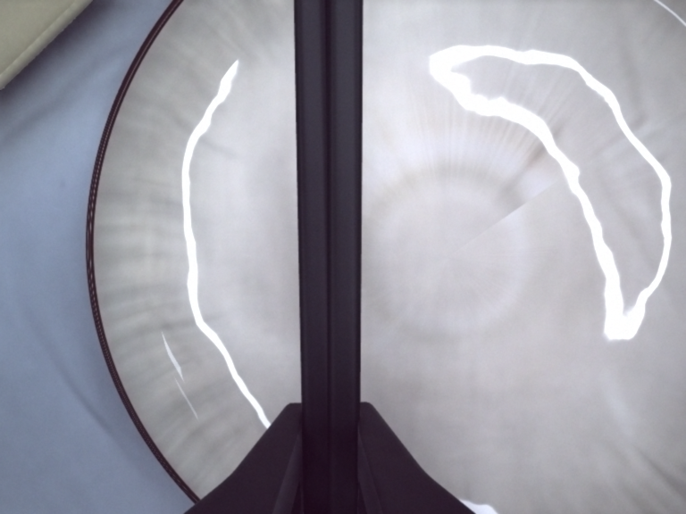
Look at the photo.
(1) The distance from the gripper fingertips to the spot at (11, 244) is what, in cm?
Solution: I'd put it at 12.1 cm.
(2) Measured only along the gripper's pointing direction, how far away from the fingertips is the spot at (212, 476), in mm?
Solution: Roughly 26 mm ahead of the tips.
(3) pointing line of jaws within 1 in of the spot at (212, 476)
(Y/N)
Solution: N.
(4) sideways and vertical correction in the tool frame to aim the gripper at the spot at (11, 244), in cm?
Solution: Go 9.7 cm left and 1.1 cm up.
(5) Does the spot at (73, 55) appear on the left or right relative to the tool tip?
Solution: Left, I think.
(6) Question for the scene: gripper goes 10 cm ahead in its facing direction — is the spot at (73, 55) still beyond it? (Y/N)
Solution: N.
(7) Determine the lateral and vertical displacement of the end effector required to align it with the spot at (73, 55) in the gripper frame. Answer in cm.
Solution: You'd move 7.3 cm left and 6.4 cm up.
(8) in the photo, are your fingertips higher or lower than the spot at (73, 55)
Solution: The fingertips are lower in the photo.
